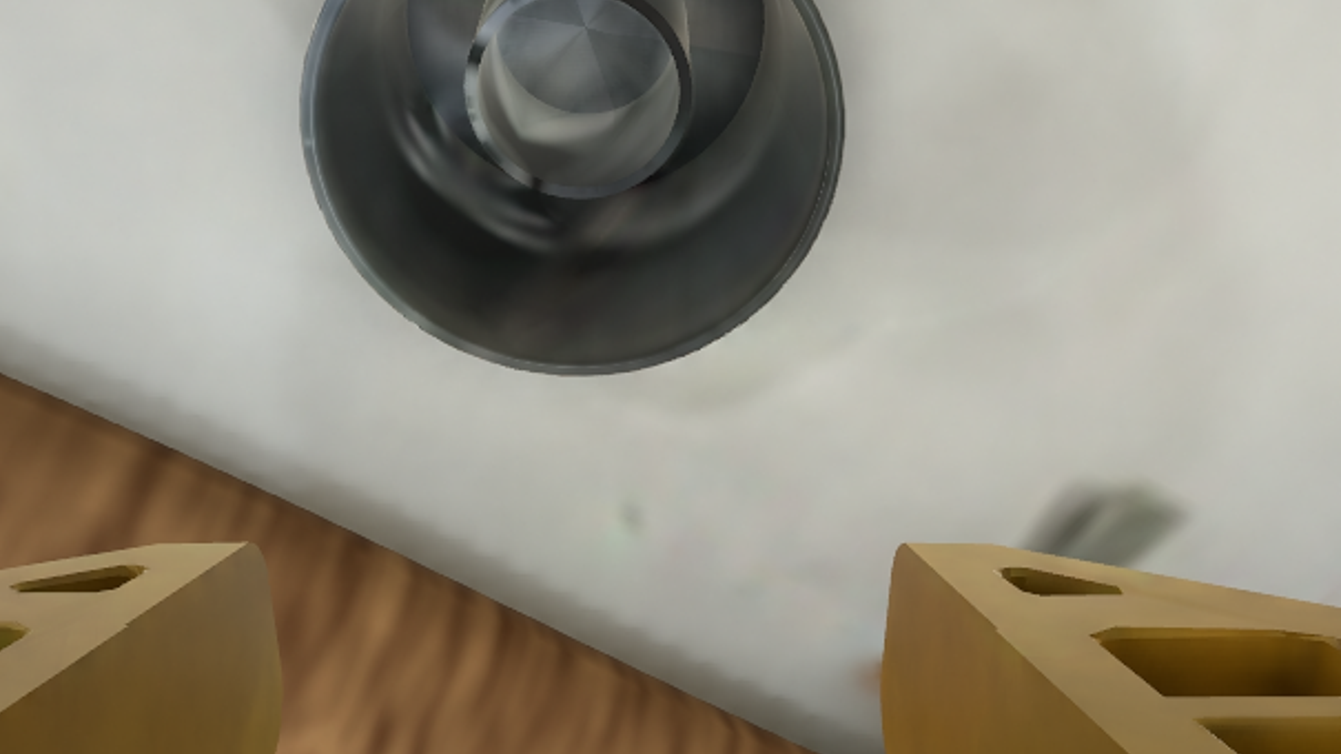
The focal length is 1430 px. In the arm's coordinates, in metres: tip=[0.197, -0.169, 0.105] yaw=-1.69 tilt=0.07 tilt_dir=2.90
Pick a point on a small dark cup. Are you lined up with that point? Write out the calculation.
Small dark cup: at (581, 98)
Spot straight below the gripper: (610, 27)
Gap right in the image ≈ -0.004 m
Gap up in the image ≈ -0.010 m
Image right, in the arm's axes = (cos(yaw), sin(yaw)) = (cos(-1.69), sin(-1.69)) = (-0.119, -0.993)
Image up, in the arm's axes = (-sin(yaw), cos(yaw)) = (0.993, -0.119)
Move = gap right * image right + gap up * image up = -0.004 * (-0.119, -0.993) + (-0.010) * (0.993, -0.119) = (-0.009, 0.005) m
New position = tip + move = (0.197, -0.169) + (-0.009, 0.005) = (0.188, -0.164) m
Distance to move = sqrt((-0.009)^2 + 0.005^2) = 0.010 m
Lined up (within 0.02 m)? 0.010 < 0.02, so yes
